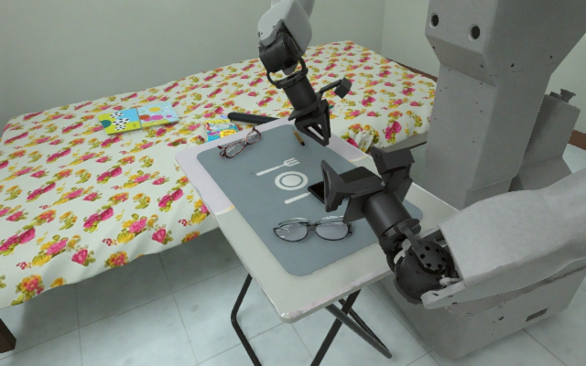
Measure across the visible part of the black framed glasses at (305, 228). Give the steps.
Actual size ≈ 14.1 cm
Edges: (273, 230), (350, 227)
Apparent size = √((350 - 273)² + (230 - 227)²) = 77 px
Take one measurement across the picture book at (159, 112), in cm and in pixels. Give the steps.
Actual size ≈ 14.7 cm
Edges: (139, 117), (174, 110)
Apparent size = √((174 - 139)² + (117 - 110)²) = 36 px
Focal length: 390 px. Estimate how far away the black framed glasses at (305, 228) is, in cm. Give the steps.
Distance from the camera = focal length · actual size / apparent size = 390 · 14.1 / 77 = 71.4 cm
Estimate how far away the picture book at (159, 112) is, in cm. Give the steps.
Distance from the camera = focal length · actual size / apparent size = 390 · 14.7 / 36 = 159.2 cm
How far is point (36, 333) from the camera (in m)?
1.264
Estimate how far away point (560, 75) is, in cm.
203.8
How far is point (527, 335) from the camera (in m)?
1.182
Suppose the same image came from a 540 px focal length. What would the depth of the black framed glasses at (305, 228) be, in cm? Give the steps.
Distance from the camera = focal length · actual size / apparent size = 540 · 14.1 / 77 = 98.9 cm
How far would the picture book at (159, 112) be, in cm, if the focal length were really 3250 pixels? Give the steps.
Distance from the camera = focal length · actual size / apparent size = 3250 · 14.7 / 36 = 1327.1 cm
